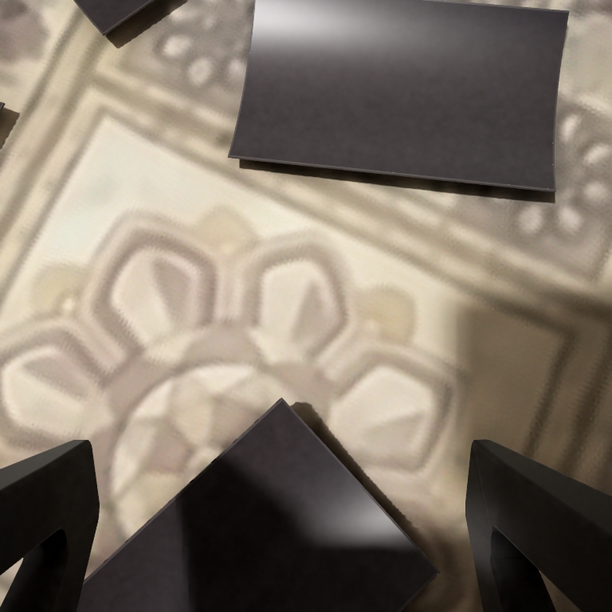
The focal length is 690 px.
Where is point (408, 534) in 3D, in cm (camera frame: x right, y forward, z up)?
(2.4, 16.0, -5.3)

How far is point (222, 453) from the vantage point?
14.7 cm

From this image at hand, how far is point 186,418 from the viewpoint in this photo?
0.167m

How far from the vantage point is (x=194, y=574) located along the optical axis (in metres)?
0.147

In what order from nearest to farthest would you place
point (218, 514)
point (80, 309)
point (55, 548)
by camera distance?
point (55, 548)
point (218, 514)
point (80, 309)

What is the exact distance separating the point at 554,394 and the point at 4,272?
140 millimetres

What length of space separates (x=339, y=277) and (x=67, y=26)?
0.101 meters

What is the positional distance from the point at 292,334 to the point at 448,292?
41 mm

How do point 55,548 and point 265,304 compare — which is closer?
point 55,548

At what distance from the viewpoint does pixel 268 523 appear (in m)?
0.149

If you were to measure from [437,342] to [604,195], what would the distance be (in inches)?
2.24

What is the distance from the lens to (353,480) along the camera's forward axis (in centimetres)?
15.1

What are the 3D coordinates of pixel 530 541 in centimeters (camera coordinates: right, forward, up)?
(2.7, 8.2, -2.8)

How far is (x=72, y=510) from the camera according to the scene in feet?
0.328

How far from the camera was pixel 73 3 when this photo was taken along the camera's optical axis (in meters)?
0.189

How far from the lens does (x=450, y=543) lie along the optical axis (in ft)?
0.524

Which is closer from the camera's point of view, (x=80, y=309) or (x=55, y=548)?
(x=55, y=548)
